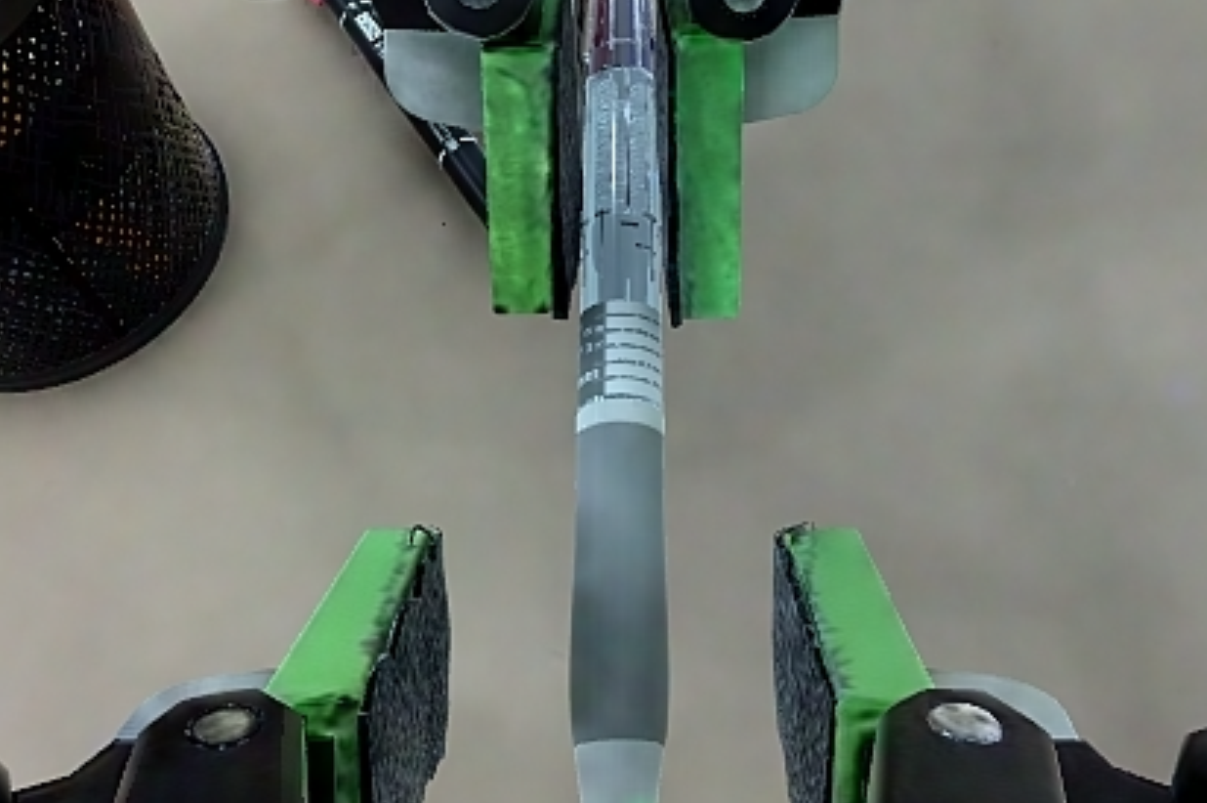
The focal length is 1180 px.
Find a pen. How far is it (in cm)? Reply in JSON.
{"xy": [610, 789], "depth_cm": 11.9}
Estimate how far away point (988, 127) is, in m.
0.292
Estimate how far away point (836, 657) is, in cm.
9.5
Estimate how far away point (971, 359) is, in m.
0.260
